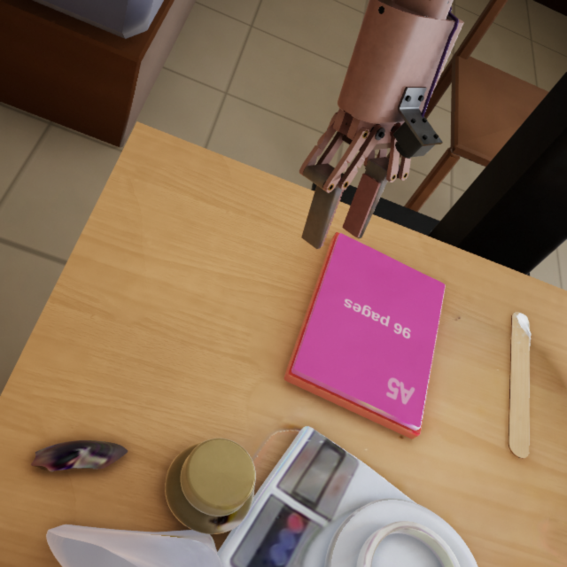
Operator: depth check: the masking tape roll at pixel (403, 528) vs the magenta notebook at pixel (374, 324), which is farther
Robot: The magenta notebook, by depth.
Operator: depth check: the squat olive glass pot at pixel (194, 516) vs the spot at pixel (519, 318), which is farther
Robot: The spot at pixel (519, 318), by depth.
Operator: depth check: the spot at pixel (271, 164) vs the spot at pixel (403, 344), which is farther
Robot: The spot at pixel (271, 164), by depth.
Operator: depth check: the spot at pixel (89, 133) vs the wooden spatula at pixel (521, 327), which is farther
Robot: The spot at pixel (89, 133), by depth.
